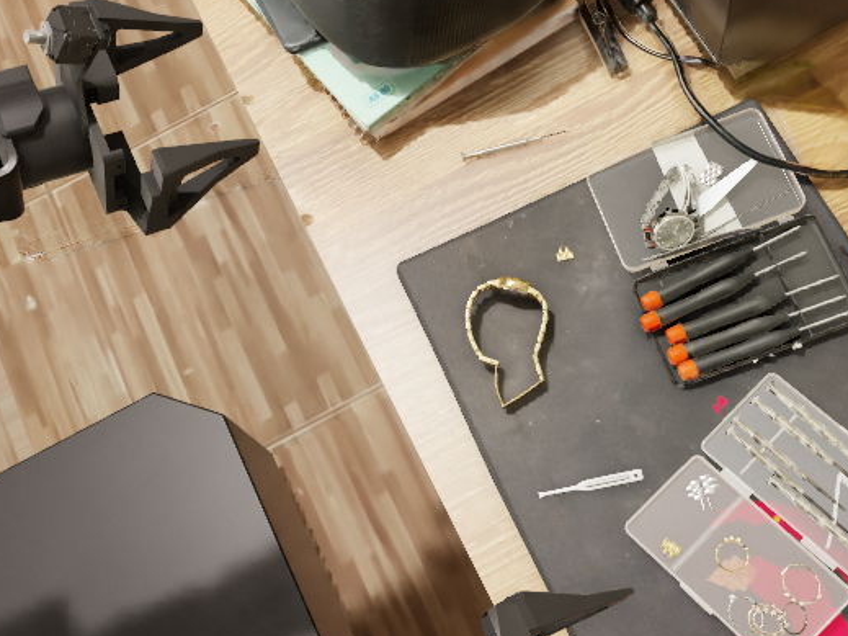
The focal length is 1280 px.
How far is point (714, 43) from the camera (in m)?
0.82
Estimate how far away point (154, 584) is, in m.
1.34
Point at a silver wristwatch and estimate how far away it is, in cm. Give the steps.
Pixel: (673, 236)
Edge pixels: (666, 171), (670, 250)
Size in the image = sqrt((670 - 666)**2 + (250 - 171)**2) = 79 px
Actual size ~ 5.2 cm
Depth = focal length * actual size / size in the image = 1280 * 5.2 / 79 = 84.3 cm
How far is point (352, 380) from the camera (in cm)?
165.2
